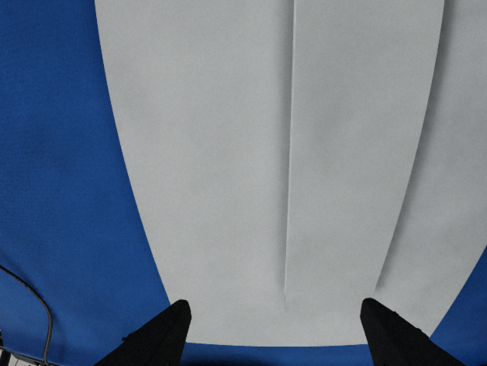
Q1. Is the white block within 4 cm of the gripper's line of approach? (Y/N)
A1. N

Q2. In this image, is the black cord less than 19 cm from the tips of the fingers? (Y/N)
A2. N

Q3. Is the robot's tool lined up with the surface at 247,189, allowing 2.7 cm of error? (Y/N)
A3. Y

